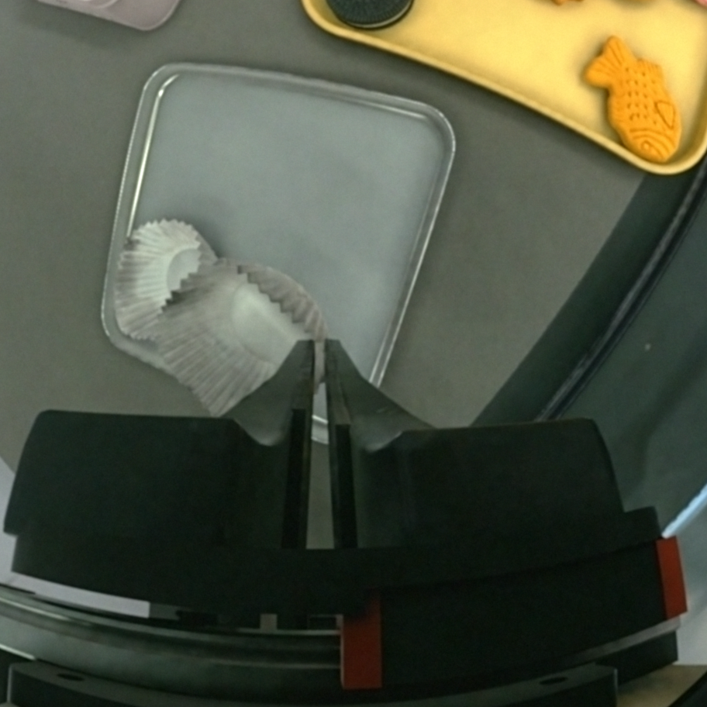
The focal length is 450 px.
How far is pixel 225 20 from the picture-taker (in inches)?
7.97

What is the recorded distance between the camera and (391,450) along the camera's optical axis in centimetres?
3.8

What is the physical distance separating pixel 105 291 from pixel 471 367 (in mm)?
228

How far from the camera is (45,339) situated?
0.301 metres

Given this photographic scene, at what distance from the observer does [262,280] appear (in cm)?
14.6

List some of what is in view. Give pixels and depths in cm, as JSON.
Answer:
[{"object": "orange fish shaped cookie", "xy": [653, 125], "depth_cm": 15.4}, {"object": "black round cookie", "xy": [385, 1], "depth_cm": 16.9}]

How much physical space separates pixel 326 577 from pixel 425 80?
0.226m

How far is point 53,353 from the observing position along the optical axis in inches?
11.90

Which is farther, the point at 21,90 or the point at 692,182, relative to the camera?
the point at 21,90

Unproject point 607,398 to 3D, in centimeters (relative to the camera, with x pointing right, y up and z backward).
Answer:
(13.7, -2.6, -21.4)

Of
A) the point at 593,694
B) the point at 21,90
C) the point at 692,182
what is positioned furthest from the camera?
the point at 21,90

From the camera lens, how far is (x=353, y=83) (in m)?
0.201

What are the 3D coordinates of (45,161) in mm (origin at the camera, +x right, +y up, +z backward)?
(-231, 144, -257)

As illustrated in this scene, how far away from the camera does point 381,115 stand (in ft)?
0.663

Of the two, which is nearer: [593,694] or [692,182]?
[593,694]

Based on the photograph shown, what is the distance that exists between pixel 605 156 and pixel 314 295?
17.1 centimetres

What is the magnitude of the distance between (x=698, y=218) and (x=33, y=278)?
451 mm

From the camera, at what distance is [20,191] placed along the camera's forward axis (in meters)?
0.271
